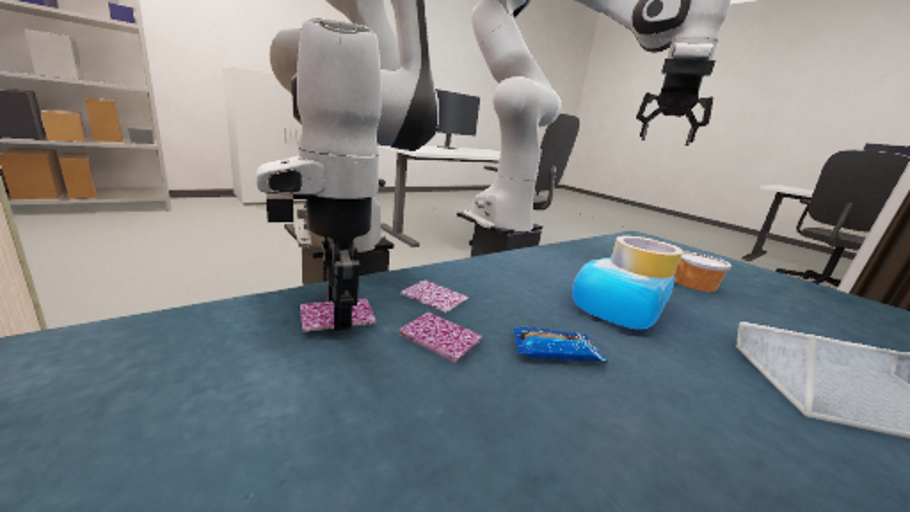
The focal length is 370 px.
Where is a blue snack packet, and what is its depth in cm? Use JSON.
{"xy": [532, 345], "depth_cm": 45.7}
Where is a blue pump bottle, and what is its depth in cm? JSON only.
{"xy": [635, 296], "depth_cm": 53.4}
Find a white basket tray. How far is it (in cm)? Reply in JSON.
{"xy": [859, 383], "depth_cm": 48.7}
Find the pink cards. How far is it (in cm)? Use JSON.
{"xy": [319, 315], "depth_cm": 47.9}
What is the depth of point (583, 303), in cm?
58.3
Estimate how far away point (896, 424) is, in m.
0.416
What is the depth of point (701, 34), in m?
0.747
